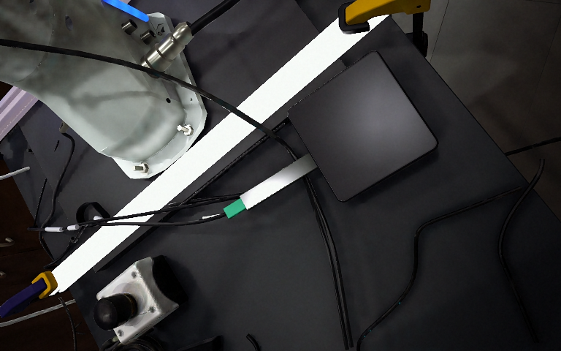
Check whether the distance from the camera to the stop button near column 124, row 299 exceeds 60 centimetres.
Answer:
no
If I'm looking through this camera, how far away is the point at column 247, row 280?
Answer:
It's 46.9 centimetres away.
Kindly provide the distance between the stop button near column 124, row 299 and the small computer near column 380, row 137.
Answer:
Just about 34.5 centimetres.
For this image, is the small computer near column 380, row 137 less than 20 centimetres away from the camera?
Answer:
no
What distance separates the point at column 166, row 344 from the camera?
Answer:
The point at column 166, row 344 sits about 51.1 centimetres away.
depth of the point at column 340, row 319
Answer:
Estimated at 38.3 centimetres.
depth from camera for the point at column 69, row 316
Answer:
Maybe 54.0 centimetres.
